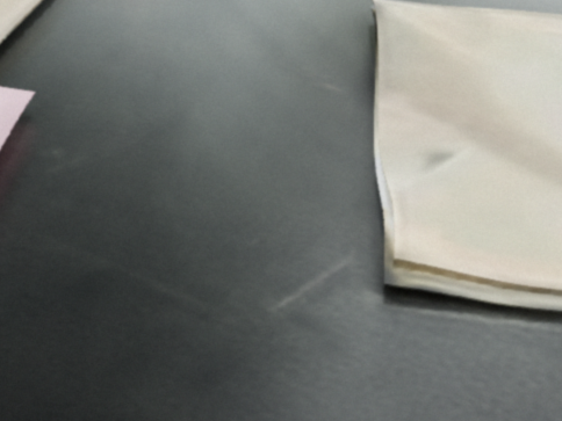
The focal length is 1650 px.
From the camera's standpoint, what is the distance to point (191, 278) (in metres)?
0.237

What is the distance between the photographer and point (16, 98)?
274 mm

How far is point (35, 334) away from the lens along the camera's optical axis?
0.728 feet

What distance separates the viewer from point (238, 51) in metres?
0.307

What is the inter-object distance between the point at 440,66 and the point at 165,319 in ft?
0.307

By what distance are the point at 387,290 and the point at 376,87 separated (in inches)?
2.57

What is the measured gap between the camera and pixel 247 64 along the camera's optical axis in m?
0.303

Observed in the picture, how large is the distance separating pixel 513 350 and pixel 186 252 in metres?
0.051

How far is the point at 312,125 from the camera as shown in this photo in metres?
0.283

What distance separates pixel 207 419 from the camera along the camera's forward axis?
208 millimetres

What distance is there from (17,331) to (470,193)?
0.250ft

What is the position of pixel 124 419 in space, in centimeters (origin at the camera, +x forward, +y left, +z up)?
(20.7, 1.9, -2.6)

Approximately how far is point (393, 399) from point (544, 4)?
0.150 metres

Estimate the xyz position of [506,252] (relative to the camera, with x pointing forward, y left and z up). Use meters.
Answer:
(0.243, -0.033, -0.006)

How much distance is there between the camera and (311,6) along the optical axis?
1.081ft

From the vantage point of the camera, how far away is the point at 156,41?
0.308m

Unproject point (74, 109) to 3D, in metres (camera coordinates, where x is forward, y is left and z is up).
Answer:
(0.281, 0.034, 0.017)
